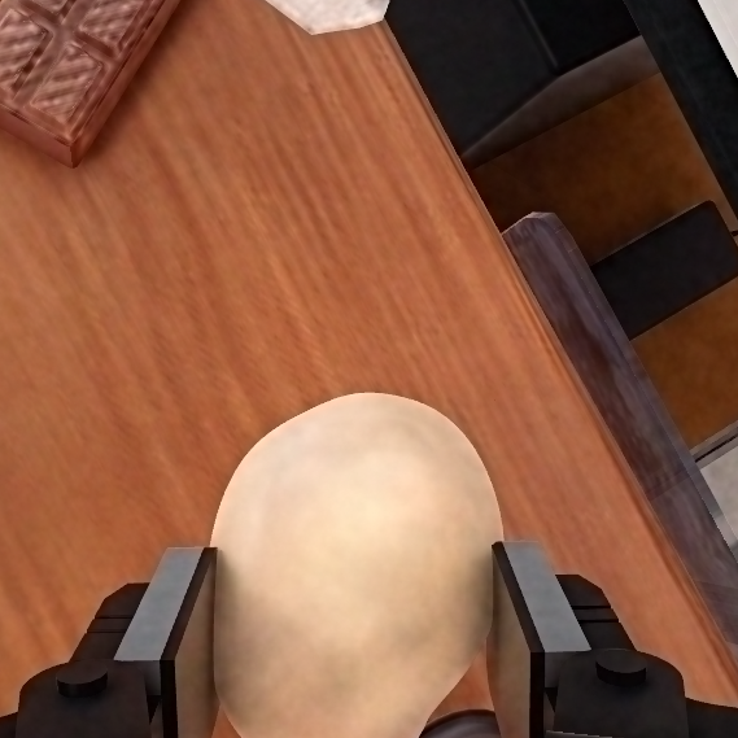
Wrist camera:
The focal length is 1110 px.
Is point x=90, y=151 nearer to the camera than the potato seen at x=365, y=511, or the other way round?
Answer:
potato seen at x=365, y=511
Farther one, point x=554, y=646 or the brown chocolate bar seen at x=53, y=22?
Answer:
brown chocolate bar seen at x=53, y=22
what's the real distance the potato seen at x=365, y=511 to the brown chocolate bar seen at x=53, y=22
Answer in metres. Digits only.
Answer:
0.145
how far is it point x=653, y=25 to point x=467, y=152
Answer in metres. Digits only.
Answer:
0.307
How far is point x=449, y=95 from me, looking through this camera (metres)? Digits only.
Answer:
0.587
